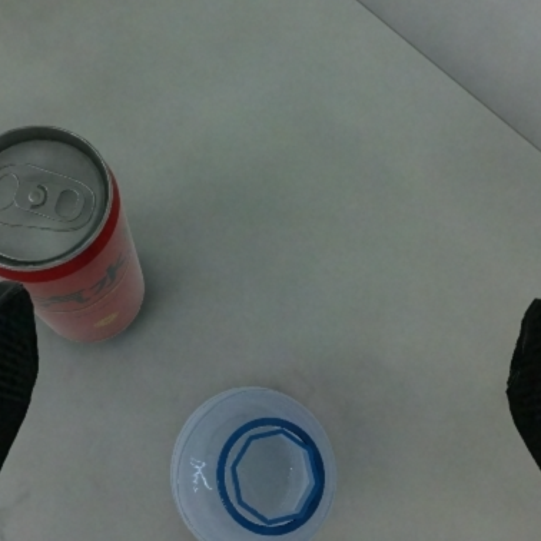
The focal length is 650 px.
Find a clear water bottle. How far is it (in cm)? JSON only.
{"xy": [284, 452], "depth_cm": 19.9}
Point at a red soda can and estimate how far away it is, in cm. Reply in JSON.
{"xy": [22, 182], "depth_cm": 22.9}
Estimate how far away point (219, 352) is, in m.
0.353
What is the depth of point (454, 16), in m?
0.391
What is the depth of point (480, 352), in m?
0.361
